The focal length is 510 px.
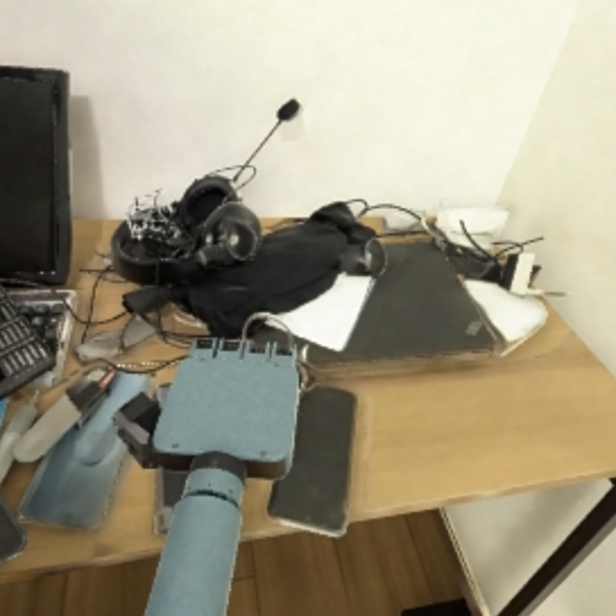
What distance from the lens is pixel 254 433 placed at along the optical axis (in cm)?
42.9

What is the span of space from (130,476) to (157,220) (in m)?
0.374

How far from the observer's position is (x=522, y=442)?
66.4cm

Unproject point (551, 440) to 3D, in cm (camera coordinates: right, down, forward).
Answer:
(29.5, 14.1, 67.3)

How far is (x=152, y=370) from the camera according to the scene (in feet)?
2.107

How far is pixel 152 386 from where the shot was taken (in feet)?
2.081

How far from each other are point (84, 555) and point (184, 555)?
7.98 inches

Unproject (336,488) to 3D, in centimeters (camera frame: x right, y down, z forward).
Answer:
(2.8, 16.5, 57.6)

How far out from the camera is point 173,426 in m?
0.431

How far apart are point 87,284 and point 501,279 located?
24.32 inches

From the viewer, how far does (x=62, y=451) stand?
56.2 centimetres

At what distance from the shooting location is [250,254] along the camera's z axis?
27.09 inches

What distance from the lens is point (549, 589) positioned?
2.876 feet

